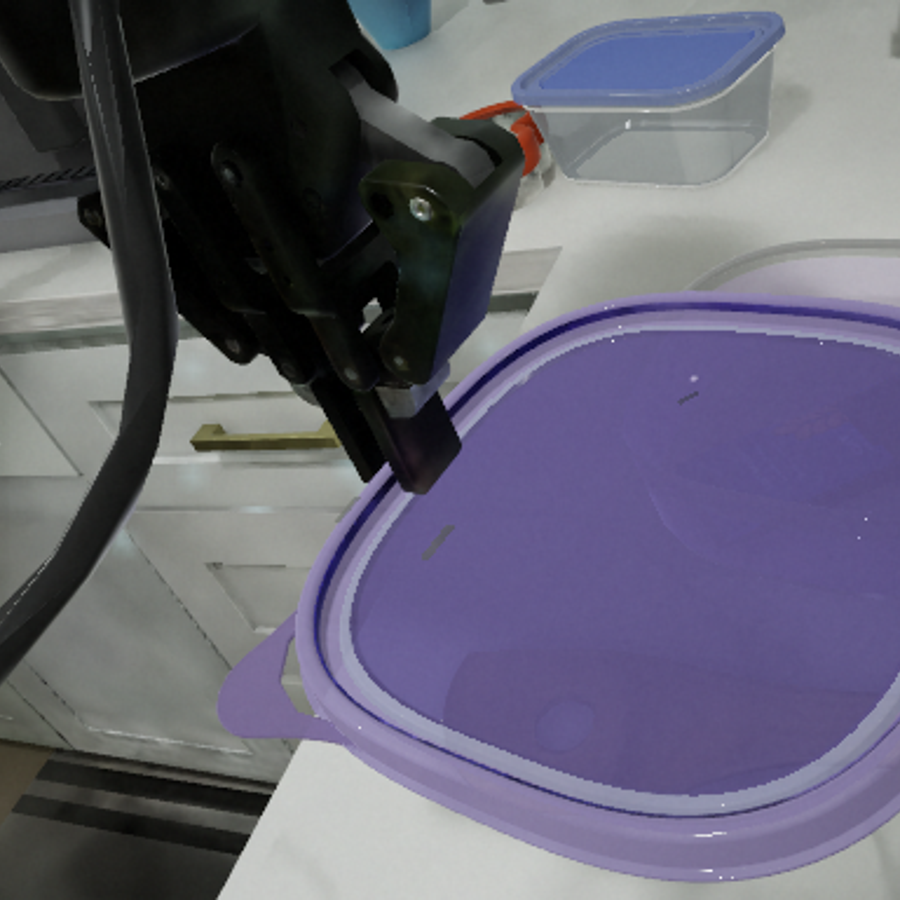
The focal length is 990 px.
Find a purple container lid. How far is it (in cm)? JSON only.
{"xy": [730, 584], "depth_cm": 21.8}
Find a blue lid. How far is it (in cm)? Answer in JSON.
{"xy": [596, 64], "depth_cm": 63.4}
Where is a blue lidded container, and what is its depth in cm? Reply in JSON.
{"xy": [655, 160], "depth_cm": 59.8}
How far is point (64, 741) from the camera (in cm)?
150.2
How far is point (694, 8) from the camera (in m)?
0.859
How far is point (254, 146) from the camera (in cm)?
20.5
